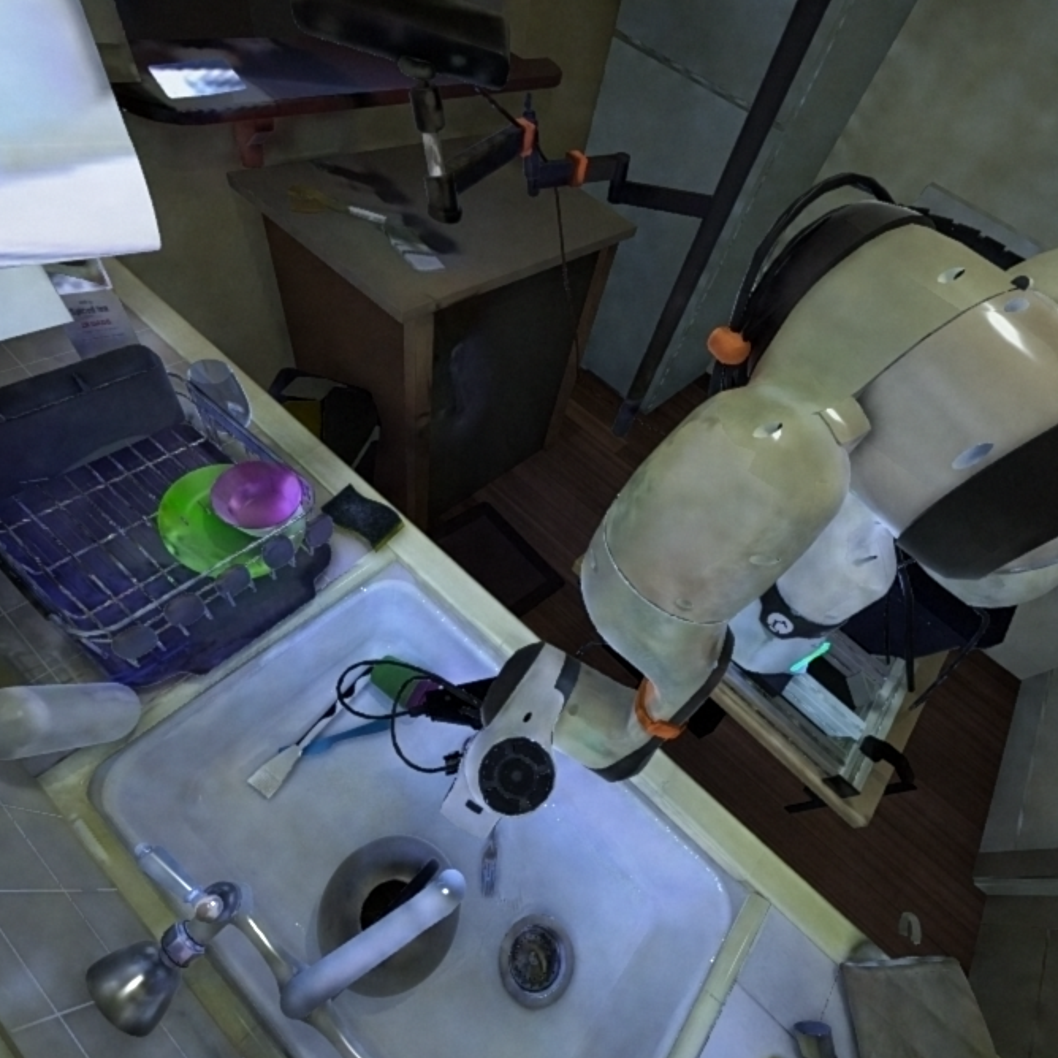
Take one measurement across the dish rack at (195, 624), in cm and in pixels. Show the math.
True size ≈ 44.5 cm
Edge pixels: (22, 380), (256, 639)
Size in pixels = √((256 − 22)² + (639 − 380)²) = 349 px
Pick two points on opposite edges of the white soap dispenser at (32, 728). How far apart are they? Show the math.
True size ≈ 6.9 cm
Edge pixels: (26, 686), (37, 755)
Size in pixels = √((37 − 26)² + (755 − 686)²) = 70 px
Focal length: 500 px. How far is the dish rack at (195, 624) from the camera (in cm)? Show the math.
Depth = focal length × true size / size in pixels = 500 × 44.5 / 349 = 63.8 cm
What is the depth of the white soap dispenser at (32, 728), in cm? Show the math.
Depth = focal length × true size / size in pixels = 500 × 6.9 / 70 = 49.3 cm
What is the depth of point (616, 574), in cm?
30.6
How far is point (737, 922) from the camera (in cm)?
66.1
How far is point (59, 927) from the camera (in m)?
0.406
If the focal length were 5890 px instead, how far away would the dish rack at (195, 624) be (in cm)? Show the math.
Depth = focal length × true size / size in pixels = 5890 × 44.5 / 349 = 751.0 cm
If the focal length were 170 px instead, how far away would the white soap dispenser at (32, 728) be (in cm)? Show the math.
Depth = focal length × true size / size in pixels = 170 × 6.9 / 70 = 16.8 cm
